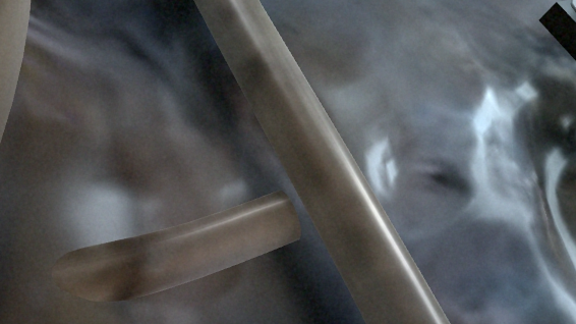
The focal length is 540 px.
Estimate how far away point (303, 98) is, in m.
0.336
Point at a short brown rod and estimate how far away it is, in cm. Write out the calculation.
Pixel: (251, 220)
Edges: (59, 287), (297, 218)
Span in the image = √((297 − 59)² + (287 − 218)²) = 248 px
Real span ≈ 14.5 cm
Distance from the camera = focal length × real span ÷ span in the image = 540 × 14.5 ÷ 248 = 31.6 cm
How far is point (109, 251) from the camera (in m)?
0.297
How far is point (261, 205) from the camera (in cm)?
34.0
